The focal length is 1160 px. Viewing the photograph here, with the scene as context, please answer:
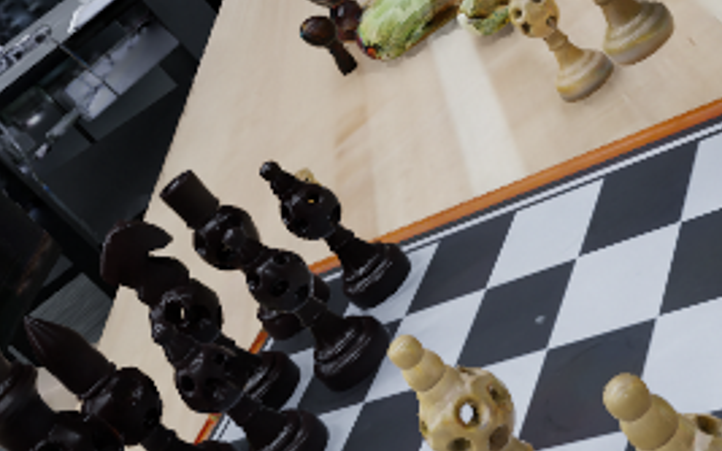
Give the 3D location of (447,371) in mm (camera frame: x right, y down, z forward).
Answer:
(19, 32, 260)

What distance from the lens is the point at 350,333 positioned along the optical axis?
0.411 metres

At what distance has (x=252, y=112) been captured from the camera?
90.5 centimetres

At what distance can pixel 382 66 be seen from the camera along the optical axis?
30.07 inches

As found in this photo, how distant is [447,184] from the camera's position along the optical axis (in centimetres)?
54.2

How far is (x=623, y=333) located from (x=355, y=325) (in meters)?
0.116

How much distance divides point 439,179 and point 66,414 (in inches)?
9.15

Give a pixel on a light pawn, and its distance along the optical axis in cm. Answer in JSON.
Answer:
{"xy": [639, 31], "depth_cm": 39.6}

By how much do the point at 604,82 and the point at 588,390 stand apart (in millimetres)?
221

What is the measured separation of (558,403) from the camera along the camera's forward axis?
1.057 feet

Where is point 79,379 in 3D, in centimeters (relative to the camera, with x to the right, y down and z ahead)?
(-9.0, 4.9, 39.7)

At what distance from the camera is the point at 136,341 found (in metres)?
0.675

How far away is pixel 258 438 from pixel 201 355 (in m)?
0.034

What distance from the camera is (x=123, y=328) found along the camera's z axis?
2.331 feet

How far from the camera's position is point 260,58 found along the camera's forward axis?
1039 mm

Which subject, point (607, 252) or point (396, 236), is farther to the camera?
point (396, 236)
